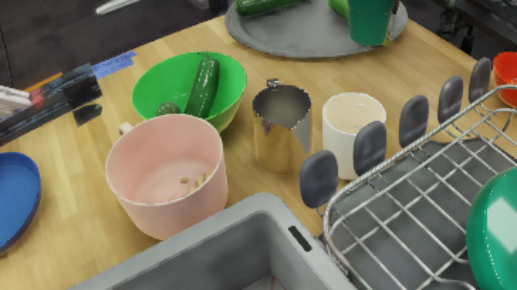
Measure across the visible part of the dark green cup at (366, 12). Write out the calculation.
True size: about 6.4 cm
Edges: (347, 12), (392, 12)
Size in pixels = 392 - 347 = 45 px
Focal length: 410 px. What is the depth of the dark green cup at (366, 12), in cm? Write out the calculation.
Depth = focal length * true size / size in pixels = 410 * 6.4 / 45 = 58.3 cm
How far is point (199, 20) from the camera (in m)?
2.231
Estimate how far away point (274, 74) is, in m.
0.640
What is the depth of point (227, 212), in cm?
31.8
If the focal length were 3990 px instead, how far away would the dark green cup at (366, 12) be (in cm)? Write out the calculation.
Depth = focal length * true size / size in pixels = 3990 * 6.4 / 45 = 567.5 cm
